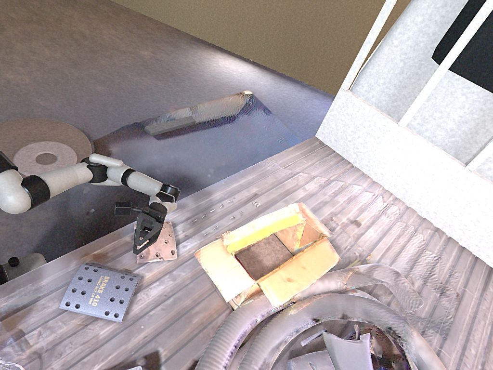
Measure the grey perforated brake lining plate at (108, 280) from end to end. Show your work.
Physical size ≈ 20.0 cm
Opposite edges: (68, 285), (129, 300)
Size in pixels = √((129 − 68)² + (300 − 285)²) = 63 px
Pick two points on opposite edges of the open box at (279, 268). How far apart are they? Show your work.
Physical size ≈ 30.4 cm
Opposite edges: (248, 222), (297, 294)
Size in pixels = √((297 − 248)² + (294 − 222)²) = 87 px
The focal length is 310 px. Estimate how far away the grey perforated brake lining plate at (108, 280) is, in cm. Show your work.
Depth = focal length × physical size / size in pixels = 310 × 20.0 / 63 = 98.4 cm
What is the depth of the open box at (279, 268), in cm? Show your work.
Depth = focal length × physical size / size in pixels = 310 × 30.4 / 87 = 108.3 cm
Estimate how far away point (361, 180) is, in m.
1.989
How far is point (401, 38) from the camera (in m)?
1.742
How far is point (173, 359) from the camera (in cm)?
99.4
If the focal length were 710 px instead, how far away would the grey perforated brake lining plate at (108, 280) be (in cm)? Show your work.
Depth = focal length × physical size / size in pixels = 710 × 20.0 / 63 = 225.4 cm
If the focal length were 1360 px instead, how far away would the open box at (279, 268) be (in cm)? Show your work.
Depth = focal length × physical size / size in pixels = 1360 × 30.4 / 87 = 475.2 cm
